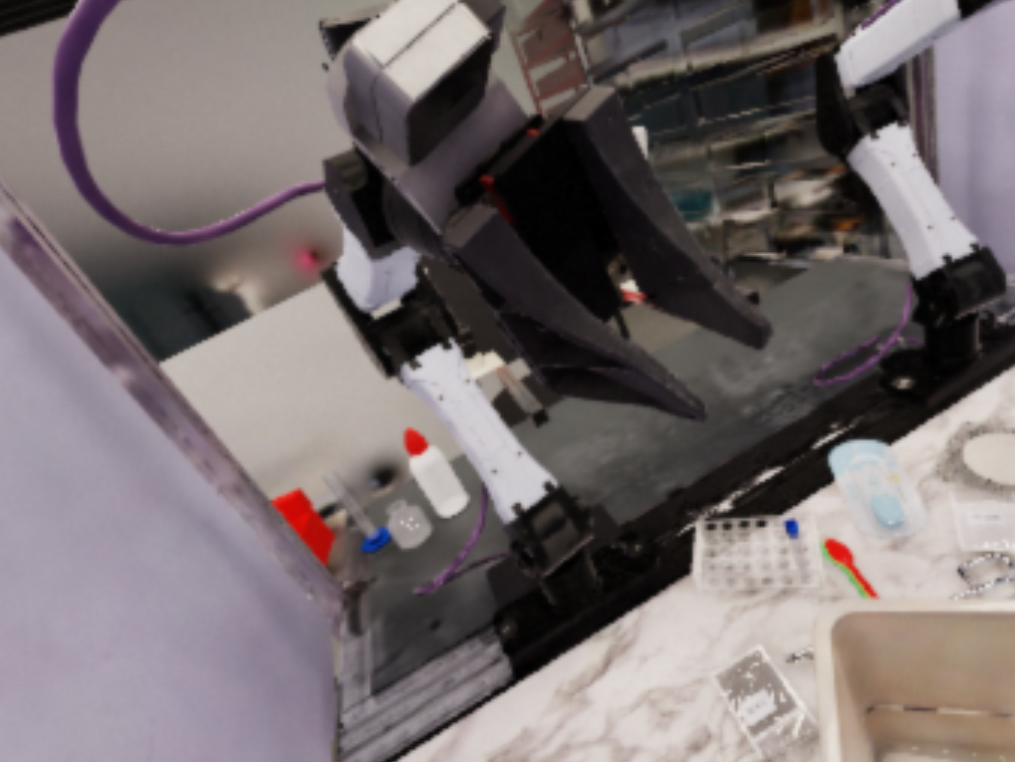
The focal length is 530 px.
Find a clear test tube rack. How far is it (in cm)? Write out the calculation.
Pixel: (772, 543)
Edges: (692, 558), (818, 549)
Span in pixels = sqrt((818 - 692)^2 + (558 - 549)^2) = 126 px
True span: about 13.0 cm
Depth = focal length * true span / span in pixels = 530 * 13.0 / 126 = 54.7 cm
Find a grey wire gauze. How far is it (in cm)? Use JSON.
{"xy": [1004, 459], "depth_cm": 58.1}
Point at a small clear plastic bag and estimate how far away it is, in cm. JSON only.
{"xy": [974, 522], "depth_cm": 53.6}
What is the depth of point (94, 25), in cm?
17.5
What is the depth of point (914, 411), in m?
0.71
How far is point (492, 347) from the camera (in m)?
1.90
